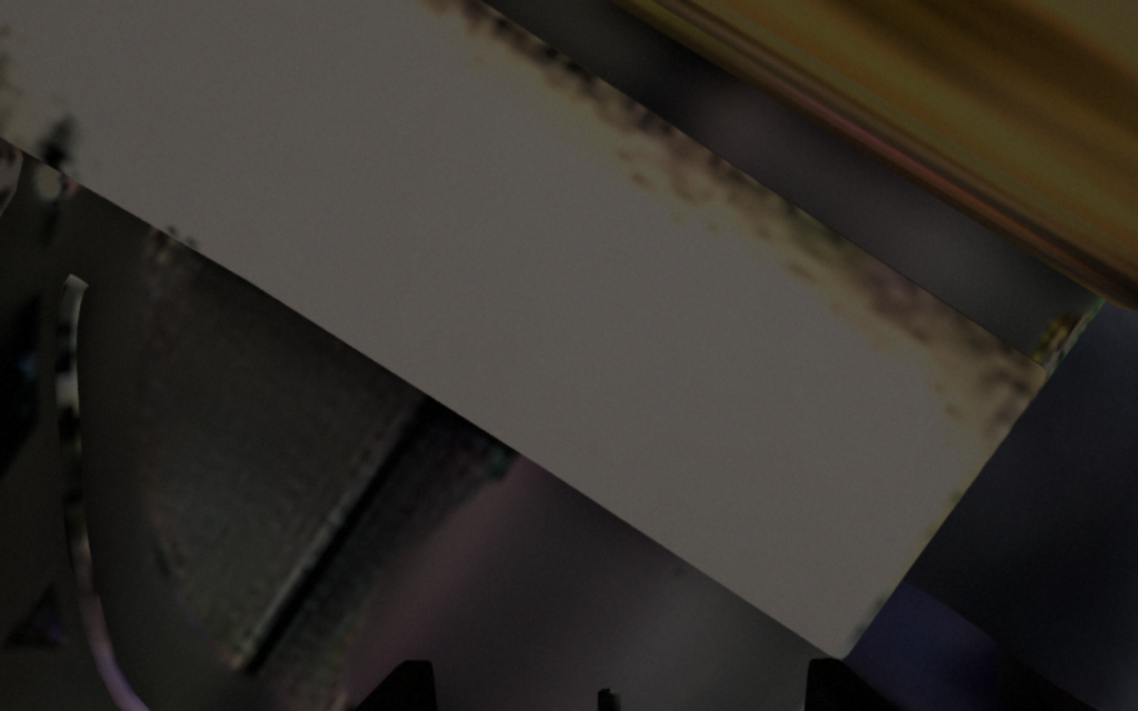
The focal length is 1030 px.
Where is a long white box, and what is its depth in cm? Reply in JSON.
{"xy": [779, 479], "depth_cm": 14.4}
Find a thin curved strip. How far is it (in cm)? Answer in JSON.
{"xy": [72, 284], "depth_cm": 16.8}
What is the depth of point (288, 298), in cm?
14.3
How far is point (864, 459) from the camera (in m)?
0.14
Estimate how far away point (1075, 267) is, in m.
0.16
